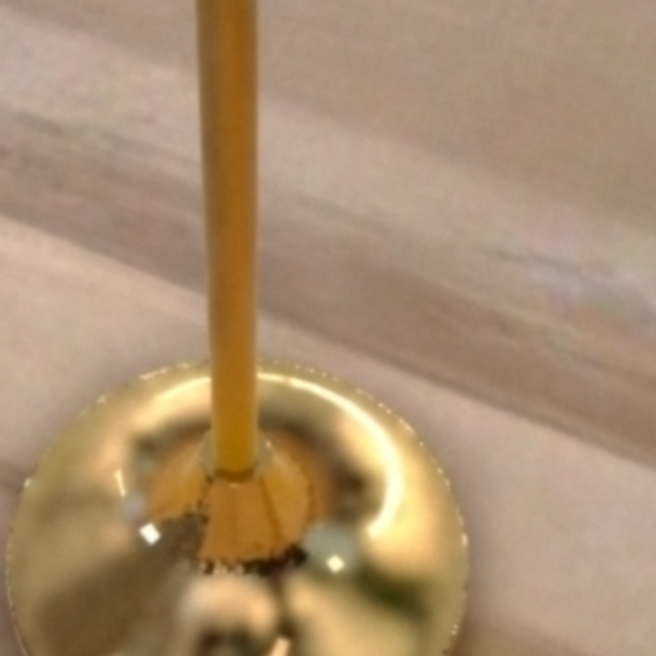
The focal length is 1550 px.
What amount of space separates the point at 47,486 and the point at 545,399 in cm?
8.0

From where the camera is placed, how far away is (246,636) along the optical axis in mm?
211

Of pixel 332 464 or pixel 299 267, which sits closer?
pixel 332 464

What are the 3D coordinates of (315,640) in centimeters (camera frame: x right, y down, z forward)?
(-0.2, 4.3, 21.3)

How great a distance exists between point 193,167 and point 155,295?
0.029 metres

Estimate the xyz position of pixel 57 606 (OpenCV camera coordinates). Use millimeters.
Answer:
(-38, 39, 218)

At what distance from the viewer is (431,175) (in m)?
0.276

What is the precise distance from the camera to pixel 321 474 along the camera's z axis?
22.5 cm

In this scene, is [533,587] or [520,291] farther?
[520,291]

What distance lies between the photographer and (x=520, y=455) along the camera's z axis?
0.243 metres

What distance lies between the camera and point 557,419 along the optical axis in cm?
24.8

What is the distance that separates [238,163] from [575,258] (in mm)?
124

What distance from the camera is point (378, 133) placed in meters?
0.282

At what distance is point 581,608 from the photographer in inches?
9.01

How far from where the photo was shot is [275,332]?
0.837 feet

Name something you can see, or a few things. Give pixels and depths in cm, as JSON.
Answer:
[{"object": "gold candle stick holder", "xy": [193, 557], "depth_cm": 21.1}]
